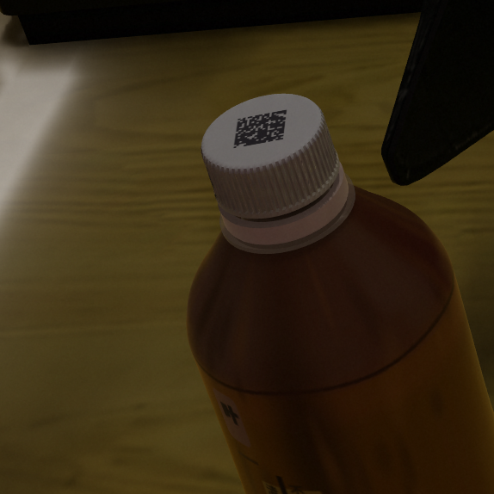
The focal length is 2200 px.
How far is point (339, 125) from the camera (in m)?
0.820
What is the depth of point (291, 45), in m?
0.875
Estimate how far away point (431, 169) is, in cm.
61.5
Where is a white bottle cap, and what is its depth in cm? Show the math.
Location: (251, 152)
Opposite edges: (209, 176), (330, 135)
Apparent span = √((330 − 209)² + (176 − 135)²) = 128 px
Actual span ≈ 2.9 cm
Distance = focal length × actual span / apparent span = 2200 × 2.9 / 128 = 49.8 cm
